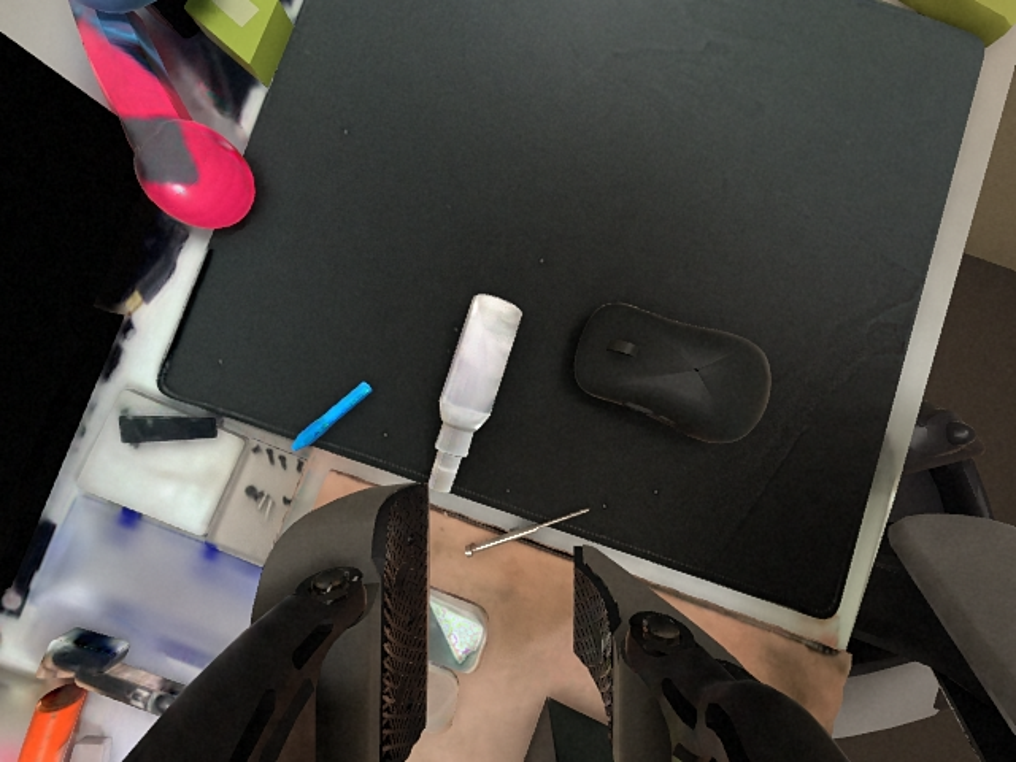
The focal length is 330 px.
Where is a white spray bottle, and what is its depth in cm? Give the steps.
Location: (457, 410)
Endpoints: (437, 490), (500, 298)
Apparent span = √((500 − 437)² + (490 − 298)²) = 202 px
True span ≈ 11.1 cm
Distance = focal length × true span / apparent span = 330 × 11.1 / 202 = 18.1 cm
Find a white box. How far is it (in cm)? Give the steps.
Location: (167, 480)
Endpoints: (98, 435), (228, 490)
Apparent span = √((228 − 98)² + (490 − 435)²) = 141 px
True span ≈ 8.7 cm
Distance = focal length × true span / apparent span = 330 × 8.7 / 141 = 20.4 cm
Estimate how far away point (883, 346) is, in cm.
21.0
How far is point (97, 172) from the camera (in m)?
0.17
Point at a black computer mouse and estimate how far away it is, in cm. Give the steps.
Location: (623, 359)
Endpoints: (579, 341), (766, 403)
Apparent span = √((766 − 579)² + (403 − 341)²) = 197 px
True span ≈ 10.7 cm
Distance = focal length × true span / apparent span = 330 × 10.7 / 197 = 17.9 cm
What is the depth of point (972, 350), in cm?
96.8
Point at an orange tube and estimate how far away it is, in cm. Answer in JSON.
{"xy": [42, 740], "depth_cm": 18.3}
